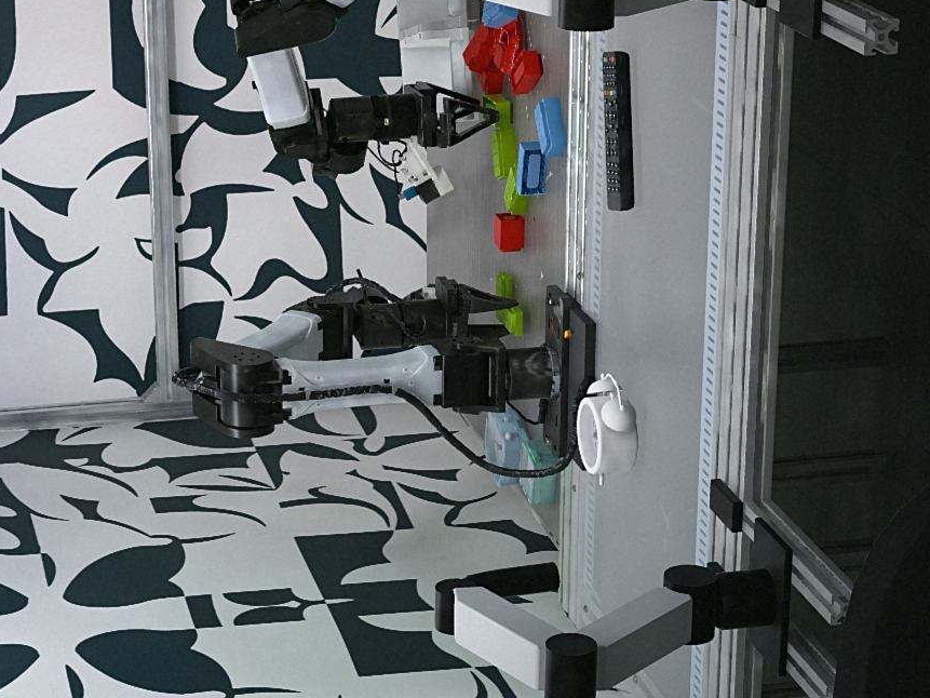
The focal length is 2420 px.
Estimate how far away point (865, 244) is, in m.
3.91
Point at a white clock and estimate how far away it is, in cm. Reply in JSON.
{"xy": [595, 428], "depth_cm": 267.1}
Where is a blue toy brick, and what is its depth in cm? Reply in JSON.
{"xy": [546, 122], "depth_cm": 287.8}
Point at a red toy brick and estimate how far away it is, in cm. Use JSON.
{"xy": [511, 233], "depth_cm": 307.7}
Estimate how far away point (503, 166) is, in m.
3.08
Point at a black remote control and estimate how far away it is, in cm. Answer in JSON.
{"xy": [622, 108], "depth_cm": 259.8}
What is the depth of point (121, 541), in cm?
320.1
